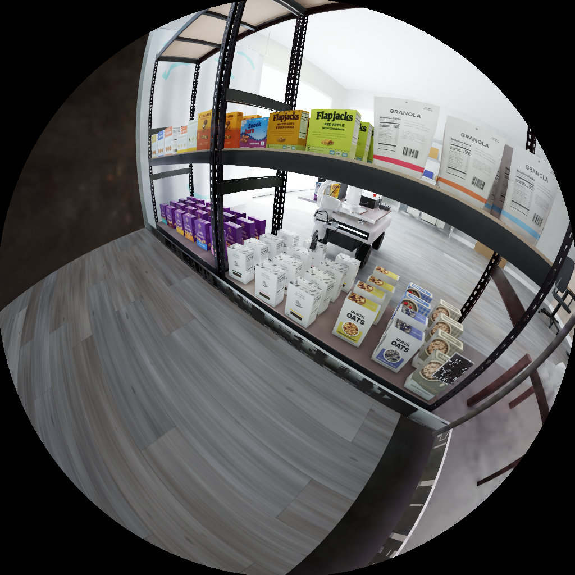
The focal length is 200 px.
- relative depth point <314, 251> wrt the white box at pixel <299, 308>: 0.279 m.
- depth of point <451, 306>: 0.710 m.
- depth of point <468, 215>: 0.289 m.
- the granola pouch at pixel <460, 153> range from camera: 0.267 m.
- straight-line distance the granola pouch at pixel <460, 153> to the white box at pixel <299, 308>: 0.754 m.
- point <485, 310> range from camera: 1.213 m.
